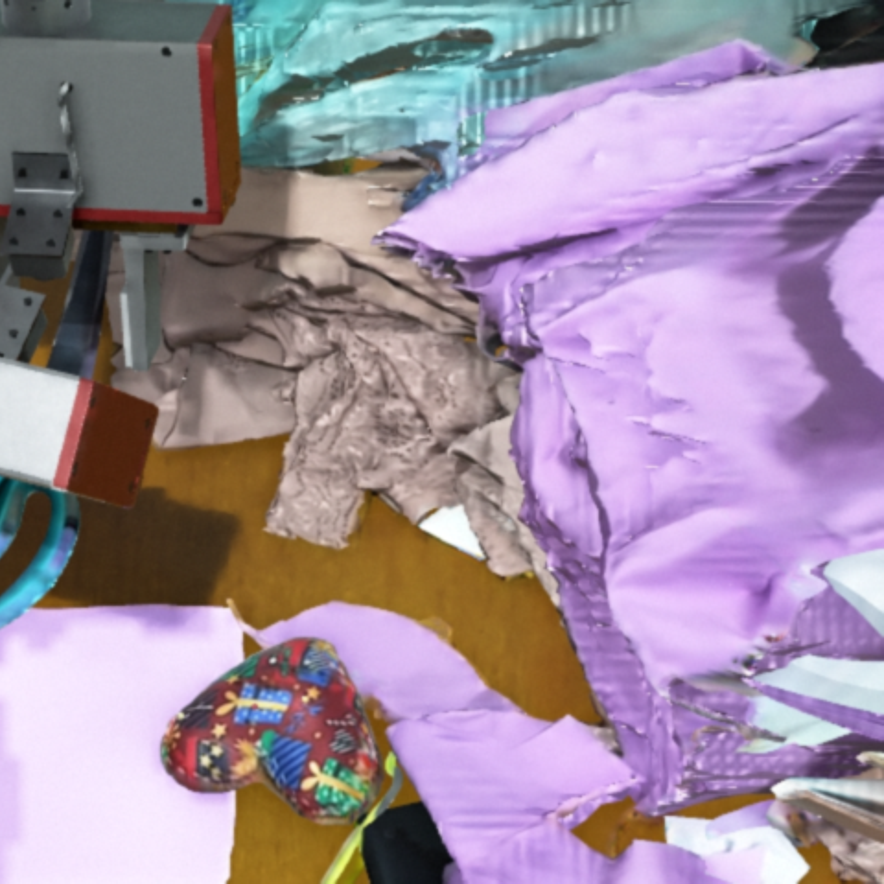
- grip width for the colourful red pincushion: 0.08 meters
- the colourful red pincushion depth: 1.57 meters
